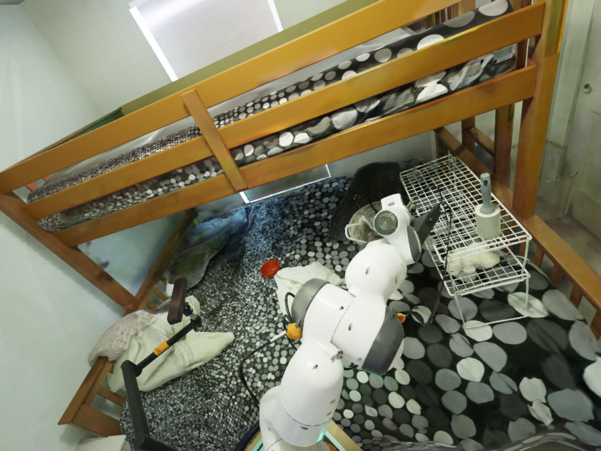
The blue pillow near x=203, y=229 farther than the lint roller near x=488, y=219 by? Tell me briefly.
Around 1416mm deeper.
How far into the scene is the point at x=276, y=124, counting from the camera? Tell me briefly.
The camera is 944mm from the point at x=276, y=124.
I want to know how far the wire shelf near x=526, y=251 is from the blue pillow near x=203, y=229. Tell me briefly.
~2015mm
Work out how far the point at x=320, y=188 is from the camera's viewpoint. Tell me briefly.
Maybe 2133mm.
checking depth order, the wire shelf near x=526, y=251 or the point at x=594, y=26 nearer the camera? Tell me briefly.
It's the wire shelf near x=526, y=251.
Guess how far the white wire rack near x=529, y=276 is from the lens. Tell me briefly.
About 916mm from the camera.
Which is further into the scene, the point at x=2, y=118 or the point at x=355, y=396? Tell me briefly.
The point at x=2, y=118 sits farther back.
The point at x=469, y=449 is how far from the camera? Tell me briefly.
1015mm, roughly.
